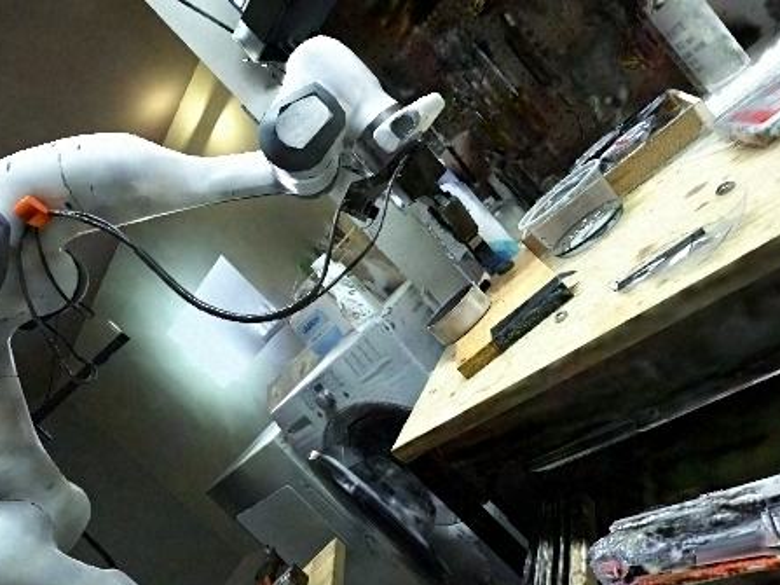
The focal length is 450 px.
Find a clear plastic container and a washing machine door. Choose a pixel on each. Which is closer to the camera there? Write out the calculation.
Clear plastic container: at (571, 205), depth ≈ 49.4 cm
Washing machine door: at (412, 509), depth ≈ 117.8 cm
Comparison: 49.4 < 117.8
Answer: clear plastic container
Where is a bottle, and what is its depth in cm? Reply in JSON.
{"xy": [702, 28], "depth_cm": 57.6}
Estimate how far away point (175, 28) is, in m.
1.03
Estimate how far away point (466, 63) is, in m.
0.82
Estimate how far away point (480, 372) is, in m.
0.46
